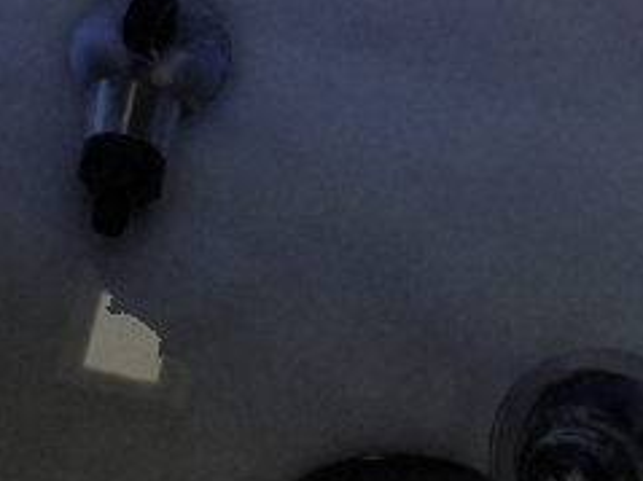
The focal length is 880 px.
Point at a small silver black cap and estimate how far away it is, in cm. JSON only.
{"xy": [122, 186], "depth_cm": 35.9}
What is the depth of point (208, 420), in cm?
34.5
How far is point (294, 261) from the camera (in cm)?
37.9
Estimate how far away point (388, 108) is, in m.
0.42
